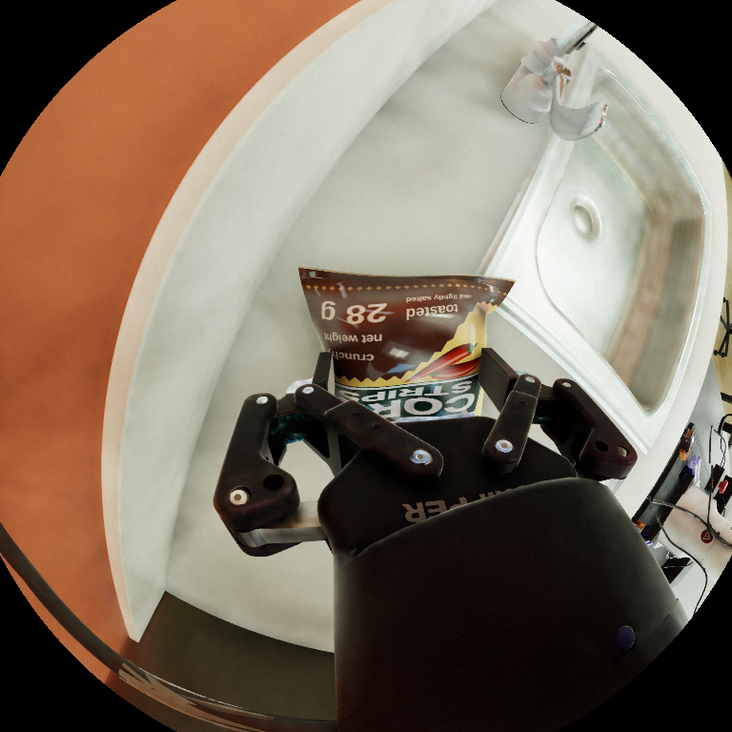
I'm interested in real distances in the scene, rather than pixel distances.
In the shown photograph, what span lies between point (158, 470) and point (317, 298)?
5.66 inches

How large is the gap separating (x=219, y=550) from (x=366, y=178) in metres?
0.359

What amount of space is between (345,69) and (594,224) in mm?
412

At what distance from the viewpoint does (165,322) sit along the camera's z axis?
3.45 inches

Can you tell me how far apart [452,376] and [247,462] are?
11.4 centimetres

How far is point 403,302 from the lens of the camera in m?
0.134

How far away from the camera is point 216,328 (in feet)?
0.463

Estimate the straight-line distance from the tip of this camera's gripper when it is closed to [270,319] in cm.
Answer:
9.2

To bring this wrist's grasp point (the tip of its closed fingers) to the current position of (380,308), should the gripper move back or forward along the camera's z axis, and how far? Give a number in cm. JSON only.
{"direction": "back", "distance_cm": 3.8}

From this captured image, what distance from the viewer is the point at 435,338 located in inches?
5.41

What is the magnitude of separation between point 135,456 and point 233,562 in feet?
0.702

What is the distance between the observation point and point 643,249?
0.286m

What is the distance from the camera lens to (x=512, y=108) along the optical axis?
0.475 ft

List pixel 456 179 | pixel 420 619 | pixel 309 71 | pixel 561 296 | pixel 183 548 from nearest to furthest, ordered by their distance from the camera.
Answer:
pixel 420 619 → pixel 309 71 → pixel 456 179 → pixel 183 548 → pixel 561 296

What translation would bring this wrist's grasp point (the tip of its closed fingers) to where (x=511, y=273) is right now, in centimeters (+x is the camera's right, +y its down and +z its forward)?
(8.2, -6.1, 1.0)

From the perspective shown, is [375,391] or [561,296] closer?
[375,391]

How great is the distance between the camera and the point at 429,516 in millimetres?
62

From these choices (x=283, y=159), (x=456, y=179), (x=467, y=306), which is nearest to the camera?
(x=283, y=159)

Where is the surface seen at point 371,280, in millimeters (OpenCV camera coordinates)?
(3, -43, 140)

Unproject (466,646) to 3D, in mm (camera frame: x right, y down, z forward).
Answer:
(12, 34, 21)

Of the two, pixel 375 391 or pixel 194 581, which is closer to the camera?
pixel 375 391

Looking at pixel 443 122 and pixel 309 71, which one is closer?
pixel 309 71

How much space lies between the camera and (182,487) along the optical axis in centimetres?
20.2

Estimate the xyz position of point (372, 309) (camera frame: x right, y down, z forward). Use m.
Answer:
(0.003, -0.027, 0.133)

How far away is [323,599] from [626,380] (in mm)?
505

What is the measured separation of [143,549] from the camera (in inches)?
5.42

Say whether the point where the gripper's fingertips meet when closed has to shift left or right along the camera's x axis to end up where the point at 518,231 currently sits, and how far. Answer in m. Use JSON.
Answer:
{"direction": "right", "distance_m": 0.090}
